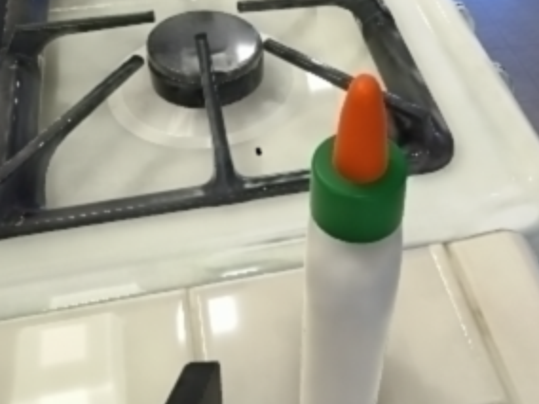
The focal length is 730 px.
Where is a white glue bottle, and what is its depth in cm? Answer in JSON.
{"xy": [334, 274], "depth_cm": 19.2}
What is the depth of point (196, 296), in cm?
30.3
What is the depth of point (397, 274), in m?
0.20
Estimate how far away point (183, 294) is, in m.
0.30
